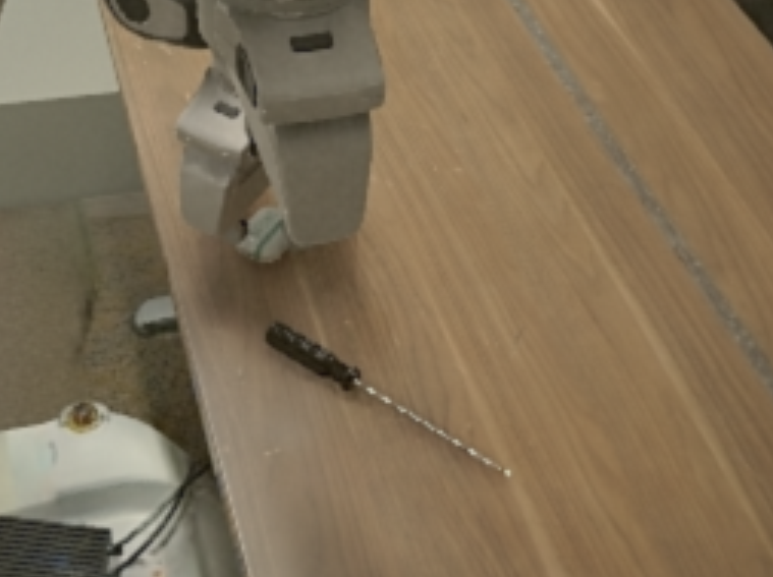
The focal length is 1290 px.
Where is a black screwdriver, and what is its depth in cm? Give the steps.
Pixel: (346, 373)
Edges: (268, 329), (509, 474)
Size in the image = √((509 − 268)² + (474 − 329)²) = 281 px
Physical size ≈ 23.5 cm
Depth = focal length × physical size ÷ size in the image = 1290 × 23.5 ÷ 281 = 107.9 cm
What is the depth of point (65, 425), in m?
1.615
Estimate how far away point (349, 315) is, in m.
1.123
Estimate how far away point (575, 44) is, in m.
1.463
